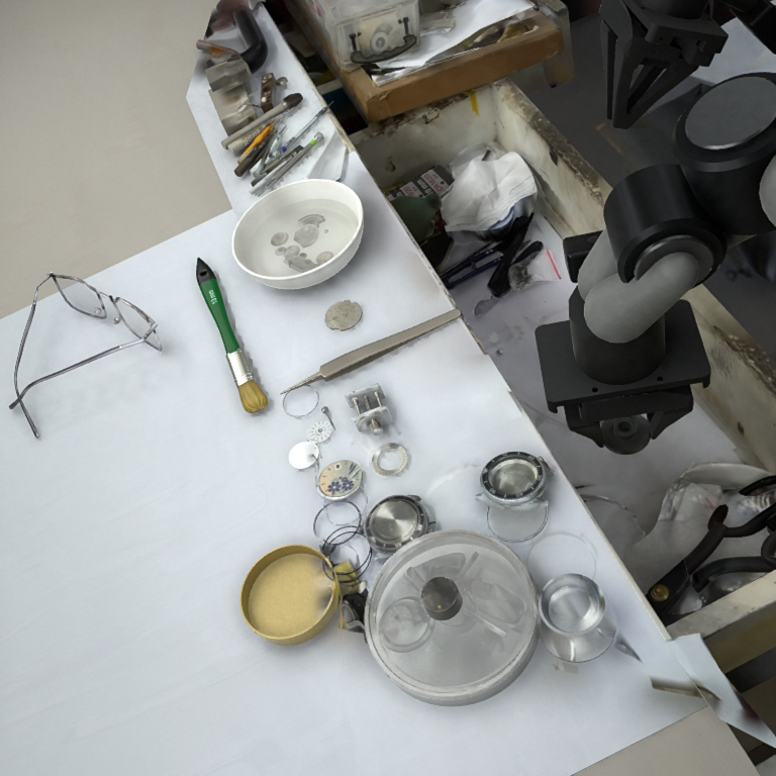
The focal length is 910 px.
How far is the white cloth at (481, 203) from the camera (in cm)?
90.1
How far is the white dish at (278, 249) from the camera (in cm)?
68.6
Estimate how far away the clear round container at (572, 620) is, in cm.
47.0
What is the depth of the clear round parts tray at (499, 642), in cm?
49.4
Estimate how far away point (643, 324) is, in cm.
51.3
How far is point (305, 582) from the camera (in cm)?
53.7
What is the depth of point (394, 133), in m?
0.916
